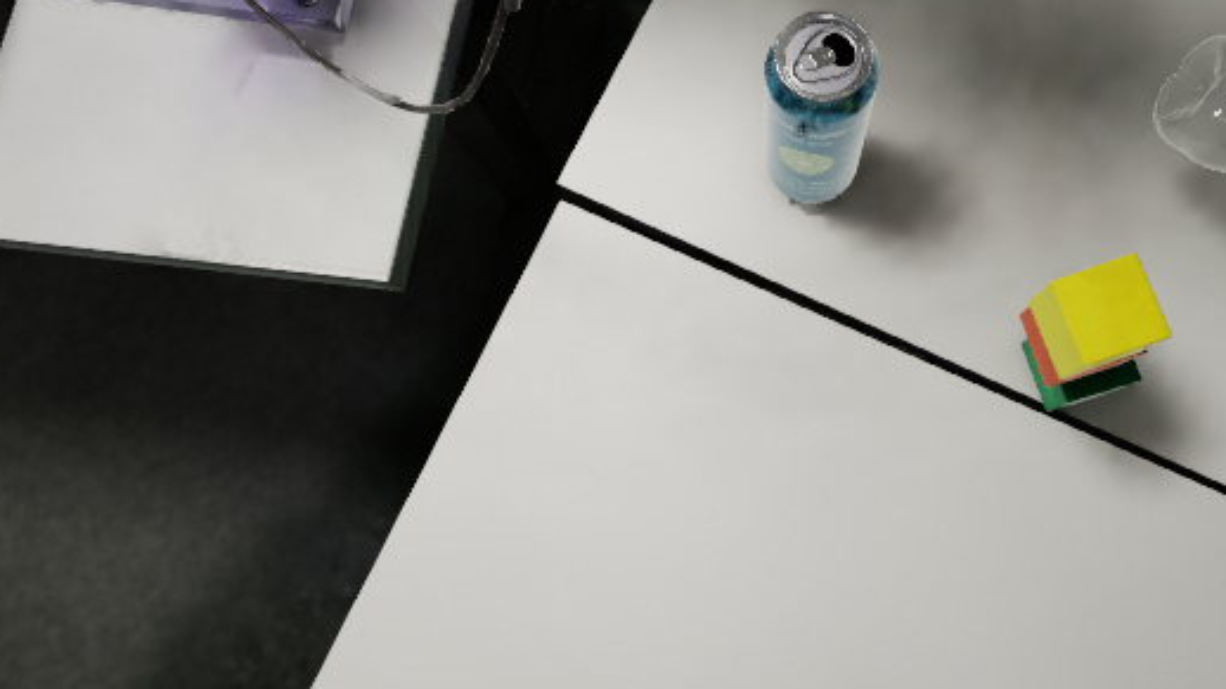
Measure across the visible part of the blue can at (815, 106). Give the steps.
Physical span ≈ 6.3 cm
Opposite edges: (765, 106), (873, 106)
Apparent span = 873 − 765 = 108 px
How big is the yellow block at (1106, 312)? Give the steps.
Physical span ≈ 6.5 cm
Opposite edges: (1041, 336), (1154, 295)
Apparent span = √((1154 − 1041)² + (336 − 295)²) = 120 px
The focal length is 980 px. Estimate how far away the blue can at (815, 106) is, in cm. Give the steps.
Depth = focal length × physical span ÷ apparent span = 980 × 6.3 ÷ 108 = 57.2 cm
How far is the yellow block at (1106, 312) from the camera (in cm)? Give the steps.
Depth = focal length × physical span ÷ apparent span = 980 × 6.5 ÷ 120 = 53.1 cm
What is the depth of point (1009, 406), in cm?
66.7
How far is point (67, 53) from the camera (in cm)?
73.6
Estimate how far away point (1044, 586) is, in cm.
64.4
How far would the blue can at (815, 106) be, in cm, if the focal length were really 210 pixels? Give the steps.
Depth = focal length × physical span ÷ apparent span = 210 × 6.3 ÷ 108 = 12.2 cm
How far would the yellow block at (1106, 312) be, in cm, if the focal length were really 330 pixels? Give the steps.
Depth = focal length × physical span ÷ apparent span = 330 × 6.5 ÷ 120 = 17.9 cm
